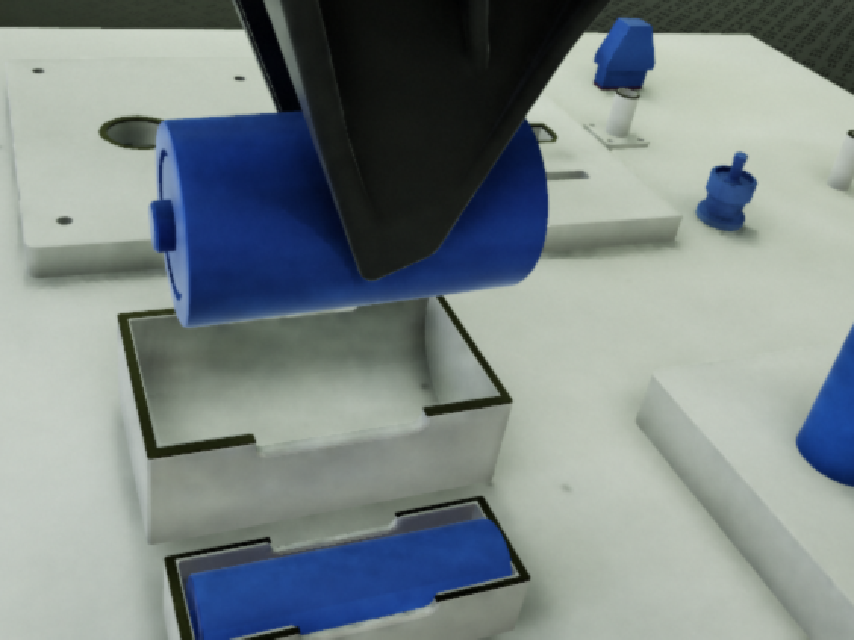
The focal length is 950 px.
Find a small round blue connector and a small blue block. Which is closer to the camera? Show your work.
Small round blue connector: at (724, 208), depth ≈ 28.3 cm
Small blue block: at (636, 44), depth ≈ 36.2 cm
Compare the depths: 28.3 < 36.2
Answer: small round blue connector
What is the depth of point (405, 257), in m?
0.144
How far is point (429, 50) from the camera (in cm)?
12.2
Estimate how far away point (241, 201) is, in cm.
13.6
